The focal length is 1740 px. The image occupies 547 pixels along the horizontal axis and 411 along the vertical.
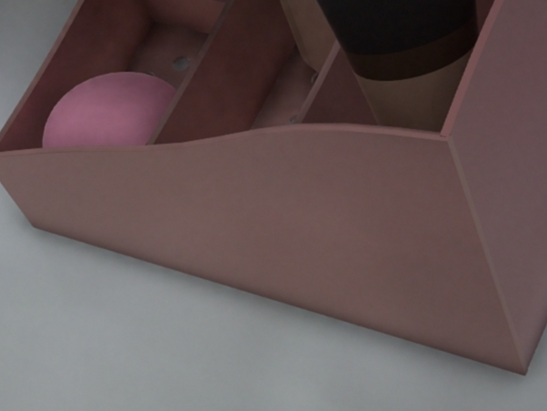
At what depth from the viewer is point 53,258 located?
1.701ft

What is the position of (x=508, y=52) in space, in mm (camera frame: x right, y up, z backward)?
(53, 34, -391)

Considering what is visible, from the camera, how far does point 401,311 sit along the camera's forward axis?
45.6 centimetres

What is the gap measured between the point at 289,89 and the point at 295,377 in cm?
9.6

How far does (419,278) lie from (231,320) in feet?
0.249

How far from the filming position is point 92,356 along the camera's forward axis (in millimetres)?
496

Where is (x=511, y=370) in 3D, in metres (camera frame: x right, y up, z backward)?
(0.062, -0.043, -0.458)

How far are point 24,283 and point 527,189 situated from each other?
0.545 feet

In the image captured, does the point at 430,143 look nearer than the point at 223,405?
Yes

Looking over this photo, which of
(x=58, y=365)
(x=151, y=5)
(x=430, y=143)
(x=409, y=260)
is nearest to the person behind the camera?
(x=430, y=143)

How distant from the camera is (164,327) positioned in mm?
495

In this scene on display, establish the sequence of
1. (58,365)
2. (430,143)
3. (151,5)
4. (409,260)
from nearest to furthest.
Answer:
(430,143) < (409,260) < (58,365) < (151,5)

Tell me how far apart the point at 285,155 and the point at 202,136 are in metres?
0.093

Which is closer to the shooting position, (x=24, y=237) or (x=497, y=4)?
(x=497, y=4)

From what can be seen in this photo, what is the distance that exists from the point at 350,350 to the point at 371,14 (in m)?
0.119

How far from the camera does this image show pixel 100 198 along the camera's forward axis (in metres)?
0.482

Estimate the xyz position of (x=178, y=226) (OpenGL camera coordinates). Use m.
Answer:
(-0.026, -0.006, -0.474)

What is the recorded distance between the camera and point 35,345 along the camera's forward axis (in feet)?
1.652

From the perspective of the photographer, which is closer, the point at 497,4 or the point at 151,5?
the point at 497,4

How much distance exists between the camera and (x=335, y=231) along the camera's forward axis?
1.414 feet

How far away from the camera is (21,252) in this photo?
1.715 feet

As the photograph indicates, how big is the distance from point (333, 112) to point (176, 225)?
0.057m

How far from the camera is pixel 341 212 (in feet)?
1.378
